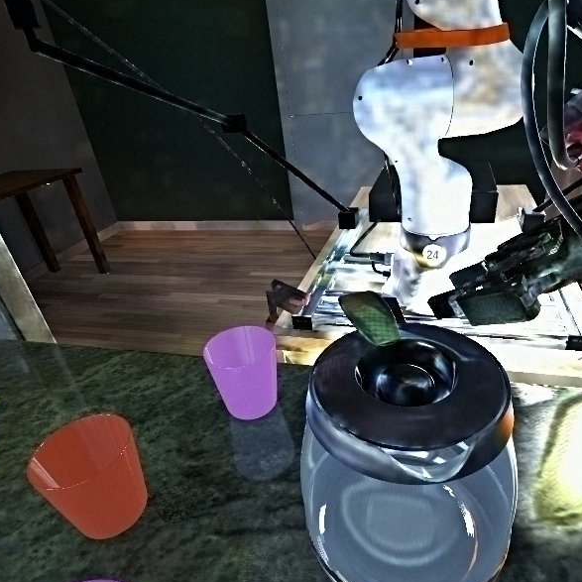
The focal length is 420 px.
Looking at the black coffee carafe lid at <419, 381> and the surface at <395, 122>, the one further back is the surface at <395, 122>.
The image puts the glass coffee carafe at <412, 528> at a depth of 8.6 inches.
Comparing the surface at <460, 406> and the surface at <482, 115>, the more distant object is the surface at <482, 115>.
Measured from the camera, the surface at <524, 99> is 7.0 inches away.
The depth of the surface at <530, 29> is 6.8 inches.
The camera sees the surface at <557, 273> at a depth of 10.9 inches.
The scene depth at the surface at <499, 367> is 9.9 inches.
